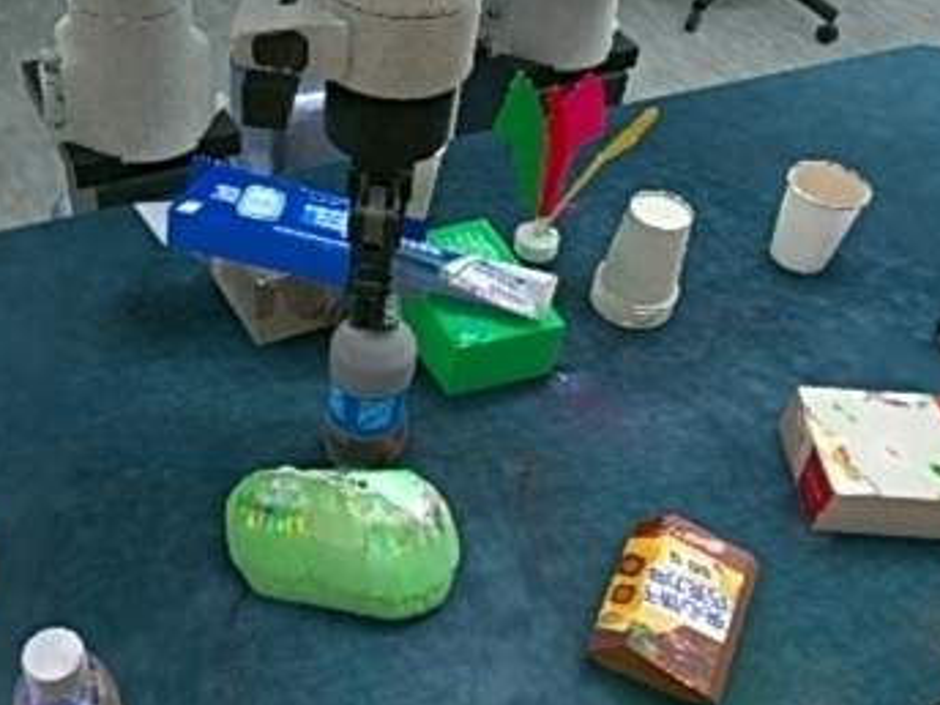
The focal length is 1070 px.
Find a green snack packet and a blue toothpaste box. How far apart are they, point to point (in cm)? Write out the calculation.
Green snack packet: pixel (400, 517), depth ≈ 72.7 cm
Blue toothpaste box: pixel (206, 219), depth ≈ 83.6 cm
Difference in the image plane ≈ 26.2 cm
Depth difference = 83.6 - 72.7 = 10.9 cm
Total distance = sqrt(difference in the image plane^2 + depth difference^2) = sqrt(26.2^2 + 10.9^2) = 28.4 cm
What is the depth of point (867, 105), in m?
1.24
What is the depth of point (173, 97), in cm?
101.7
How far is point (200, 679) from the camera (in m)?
0.68
